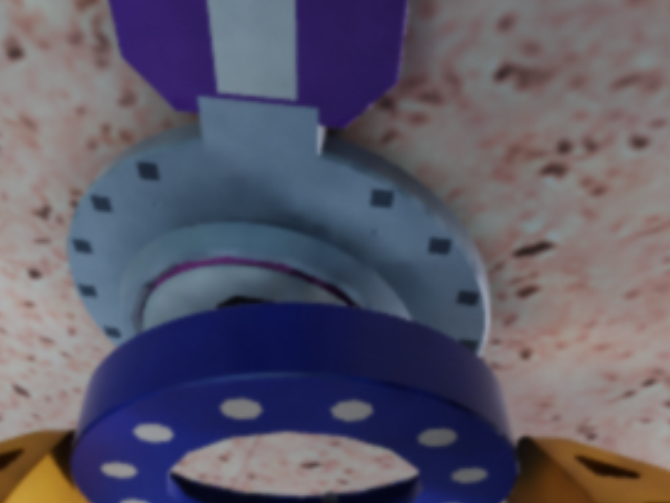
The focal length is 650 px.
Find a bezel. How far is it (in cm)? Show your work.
Location: (114, 469)
Opposite edges: (76, 430), (511, 430)
Size in the image = 511 - 76 = 435 px
Actual size ≈ 5.2 cm
Depth = focal length × actual size / size in the image = 650 × 5.2 / 435 = 7.8 cm
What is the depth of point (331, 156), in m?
0.09
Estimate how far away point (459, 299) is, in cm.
10.0
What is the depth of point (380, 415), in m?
0.07
